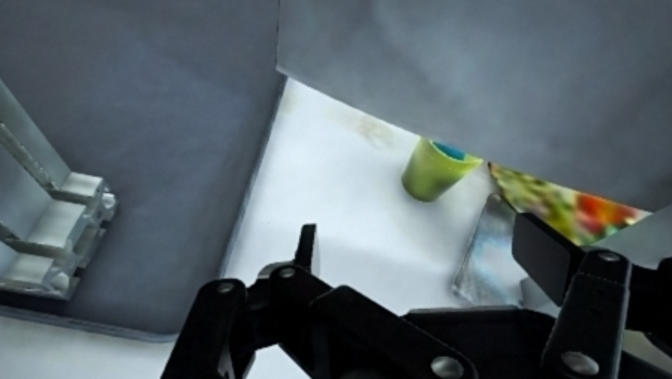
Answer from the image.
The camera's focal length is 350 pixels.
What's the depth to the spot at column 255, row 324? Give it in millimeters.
Close to 105mm.

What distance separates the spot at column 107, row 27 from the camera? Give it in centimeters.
It's roughly 38.3cm from the lens.

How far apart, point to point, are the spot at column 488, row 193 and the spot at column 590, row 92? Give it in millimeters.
Around 198mm.

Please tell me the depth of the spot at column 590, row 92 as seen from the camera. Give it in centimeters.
18.2cm.

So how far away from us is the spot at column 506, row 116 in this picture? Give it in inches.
The depth is 8.2in.

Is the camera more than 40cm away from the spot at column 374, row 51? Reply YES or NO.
NO

